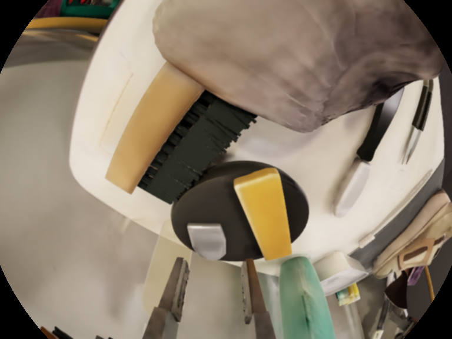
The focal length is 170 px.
> how much do i slide the jaws over and up or down so they're lined up on the yellow-orange block @ (275,235)
In cm, please. Use signs: + is right and up.
(4, 2)
> what in-plane offset gets the end effector aligned with the point at (229,319) in the wrist cam view
In cm, please. Use signs: + is right and up.
(1, -13)
> How far must I push the gripper forward so the fingertips line up with the small grey cap @ (209,248)? In cm, please.
2
> Left of the end effector or right of it, where's the point at (322,286)?
right
> To center the point at (259,166) on the gripper's axis, what sideways and vertical motion is required? In cm, please. Positive means right and up.
(3, 6)
> tcp to the point at (322,286) along the approach axis, how far
In cm, please.
8
